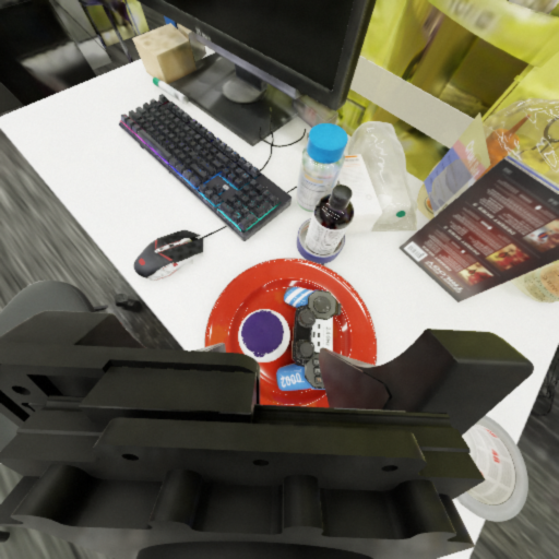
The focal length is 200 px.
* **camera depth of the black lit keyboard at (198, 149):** 428 millimeters
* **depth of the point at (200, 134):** 456 millimeters
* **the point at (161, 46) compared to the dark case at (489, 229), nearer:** the dark case at (489, 229)
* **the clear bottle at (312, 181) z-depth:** 343 millimeters
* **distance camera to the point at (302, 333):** 292 millimeters
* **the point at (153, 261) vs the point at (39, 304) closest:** the point at (153, 261)
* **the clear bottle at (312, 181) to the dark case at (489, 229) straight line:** 267 millimeters
